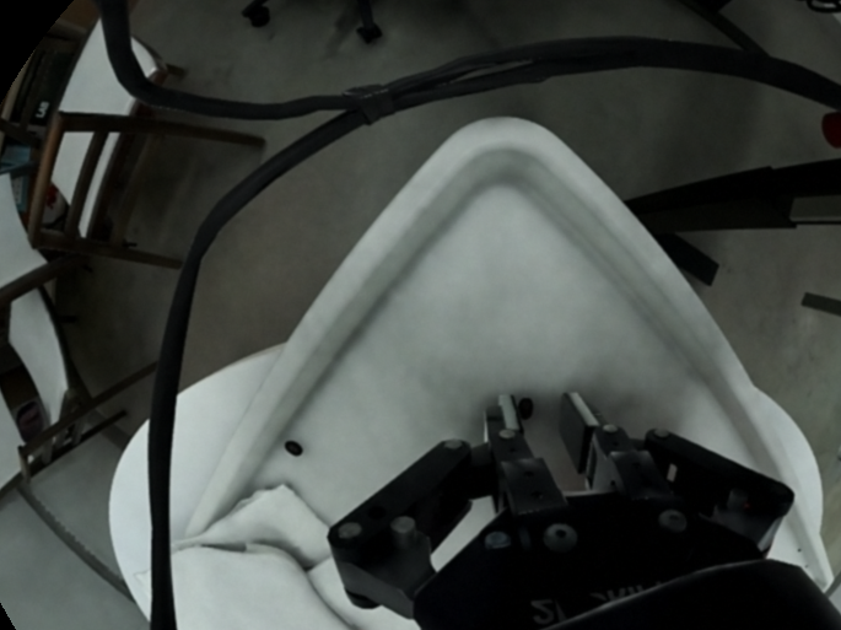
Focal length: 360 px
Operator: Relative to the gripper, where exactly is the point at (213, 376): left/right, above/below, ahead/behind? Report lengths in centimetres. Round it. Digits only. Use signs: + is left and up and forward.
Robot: (18, 1, 1)
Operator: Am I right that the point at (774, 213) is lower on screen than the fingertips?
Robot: no
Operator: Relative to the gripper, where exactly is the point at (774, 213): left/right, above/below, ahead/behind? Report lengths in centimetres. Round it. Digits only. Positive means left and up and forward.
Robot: (-35, 16, 20)
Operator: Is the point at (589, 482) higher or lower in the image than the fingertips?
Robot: lower
